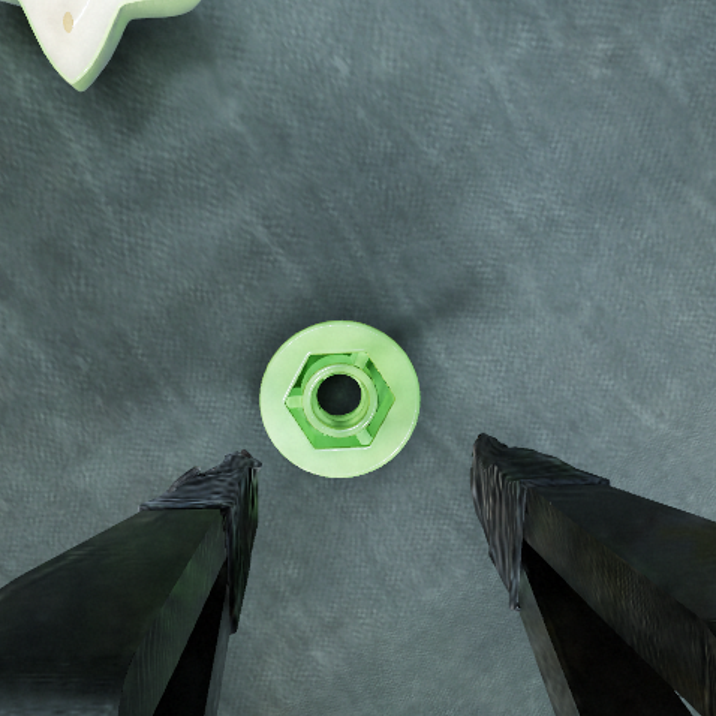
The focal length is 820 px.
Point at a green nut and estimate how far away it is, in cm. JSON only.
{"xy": [381, 409], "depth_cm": 18.3}
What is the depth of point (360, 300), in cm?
18.5
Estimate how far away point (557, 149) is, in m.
0.180
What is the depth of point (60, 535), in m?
0.193
